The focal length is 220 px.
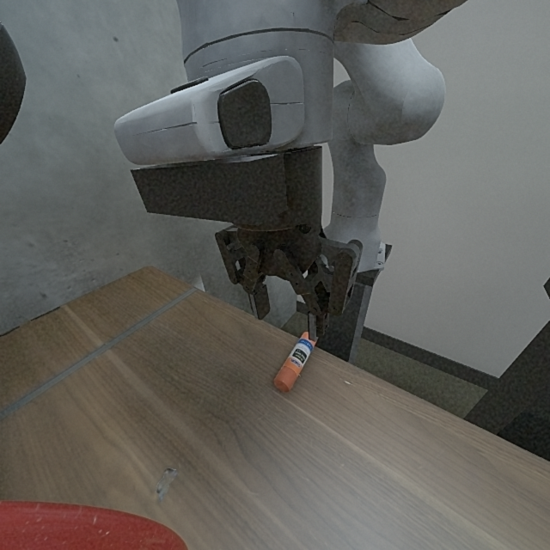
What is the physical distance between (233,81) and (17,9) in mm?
622

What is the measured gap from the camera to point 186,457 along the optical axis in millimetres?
276

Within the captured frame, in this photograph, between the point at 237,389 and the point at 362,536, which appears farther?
the point at 237,389

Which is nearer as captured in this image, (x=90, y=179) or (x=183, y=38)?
(x=183, y=38)

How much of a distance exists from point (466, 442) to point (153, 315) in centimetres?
55.7

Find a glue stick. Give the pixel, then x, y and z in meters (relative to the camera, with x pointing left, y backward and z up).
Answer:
[296, 359], at (-0.034, -0.353, -0.133)

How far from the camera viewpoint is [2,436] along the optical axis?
0.30 metres

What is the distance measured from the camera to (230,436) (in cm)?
29.2

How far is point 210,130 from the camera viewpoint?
8.4 cm

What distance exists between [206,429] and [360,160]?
1.813 feet

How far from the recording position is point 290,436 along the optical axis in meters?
0.29

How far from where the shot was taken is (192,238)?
783mm

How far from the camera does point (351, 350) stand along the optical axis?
68.1 cm

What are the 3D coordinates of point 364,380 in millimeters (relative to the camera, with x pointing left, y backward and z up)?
(-139, -348, -163)

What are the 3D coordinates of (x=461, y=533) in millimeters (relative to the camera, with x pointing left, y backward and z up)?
(-180, -216, -248)

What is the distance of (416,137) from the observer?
0.37m

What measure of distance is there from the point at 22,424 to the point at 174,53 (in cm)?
82.7

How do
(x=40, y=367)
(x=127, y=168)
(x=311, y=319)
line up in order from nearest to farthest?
(x=311, y=319)
(x=40, y=367)
(x=127, y=168)
